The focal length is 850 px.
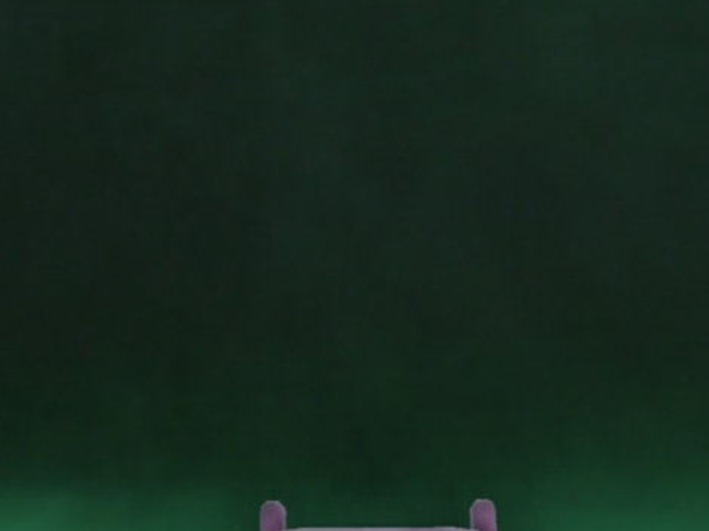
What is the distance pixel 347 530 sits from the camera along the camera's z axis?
0.09 m

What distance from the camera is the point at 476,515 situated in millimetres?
98

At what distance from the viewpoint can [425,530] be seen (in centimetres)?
9.4

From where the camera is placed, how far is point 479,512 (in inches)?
3.85
